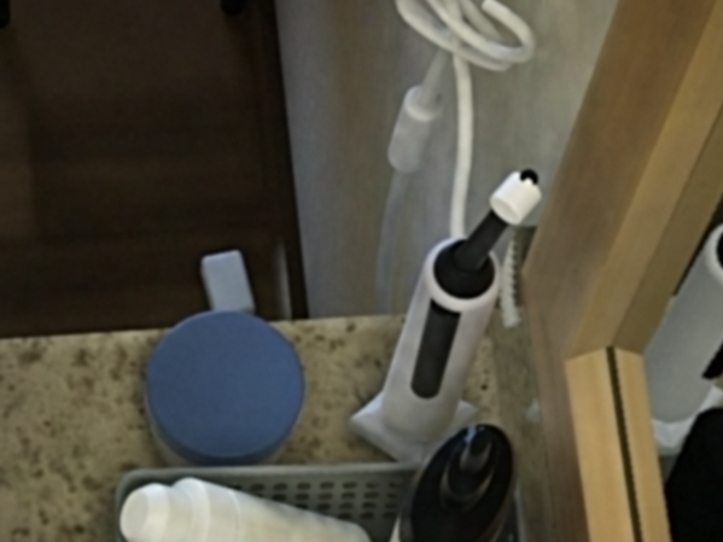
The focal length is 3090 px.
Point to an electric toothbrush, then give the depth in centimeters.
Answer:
(437, 331), 106.2 centimeters

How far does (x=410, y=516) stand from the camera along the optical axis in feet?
3.450

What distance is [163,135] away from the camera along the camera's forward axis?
2.181m

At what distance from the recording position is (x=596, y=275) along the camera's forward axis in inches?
39.57

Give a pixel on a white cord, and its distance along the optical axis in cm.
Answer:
[415, 151], 131.2 cm

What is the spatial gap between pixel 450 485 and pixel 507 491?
0.037m

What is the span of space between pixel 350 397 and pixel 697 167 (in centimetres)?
31.3

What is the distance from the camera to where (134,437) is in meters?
1.190

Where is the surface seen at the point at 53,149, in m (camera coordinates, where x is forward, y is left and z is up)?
(2.169, 0.216, 0.086)

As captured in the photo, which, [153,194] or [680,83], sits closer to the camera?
[680,83]

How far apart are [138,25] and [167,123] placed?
0.262ft

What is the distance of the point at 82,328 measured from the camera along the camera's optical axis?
2118 millimetres

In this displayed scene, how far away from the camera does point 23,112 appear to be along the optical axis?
2.178 metres

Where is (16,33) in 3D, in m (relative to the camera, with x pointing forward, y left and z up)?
(2.202, 0.246, 0.170)

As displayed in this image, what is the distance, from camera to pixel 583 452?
1054mm

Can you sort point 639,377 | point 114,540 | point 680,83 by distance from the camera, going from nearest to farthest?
1. point 680,83
2. point 639,377
3. point 114,540

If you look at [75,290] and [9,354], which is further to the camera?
[75,290]

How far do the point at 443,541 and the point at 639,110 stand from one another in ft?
0.626

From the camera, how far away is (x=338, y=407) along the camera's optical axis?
1.202 metres
